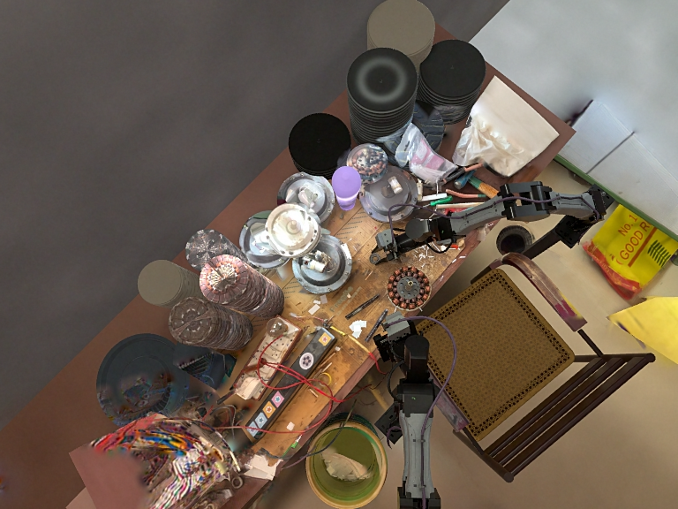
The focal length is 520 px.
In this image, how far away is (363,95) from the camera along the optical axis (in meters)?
1.429

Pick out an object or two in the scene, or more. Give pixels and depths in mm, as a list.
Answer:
- cream plastic bag (495, 143): 1610 mm
- grey fan motor (335, 272): 1566 mm

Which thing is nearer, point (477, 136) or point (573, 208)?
point (573, 208)

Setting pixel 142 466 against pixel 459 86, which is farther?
pixel 459 86

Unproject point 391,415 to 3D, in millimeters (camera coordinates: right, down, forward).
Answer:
(155, 474, 1524)

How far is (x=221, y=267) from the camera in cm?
117.5

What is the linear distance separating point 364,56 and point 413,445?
102.8 centimetres

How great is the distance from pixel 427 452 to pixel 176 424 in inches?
27.54

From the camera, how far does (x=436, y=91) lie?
5.078ft

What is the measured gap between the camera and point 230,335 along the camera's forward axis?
137.7cm

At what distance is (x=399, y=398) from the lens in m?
1.191

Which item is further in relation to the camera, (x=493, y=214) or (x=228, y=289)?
(x=493, y=214)

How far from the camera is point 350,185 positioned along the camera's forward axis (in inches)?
57.34

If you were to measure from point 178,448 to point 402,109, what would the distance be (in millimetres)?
1109

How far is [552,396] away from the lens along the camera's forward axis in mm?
1642

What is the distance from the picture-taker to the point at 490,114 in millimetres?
1612

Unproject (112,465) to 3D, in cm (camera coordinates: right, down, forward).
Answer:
(-61.6, 57.3, 140.7)

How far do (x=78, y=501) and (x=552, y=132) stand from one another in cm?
176.5
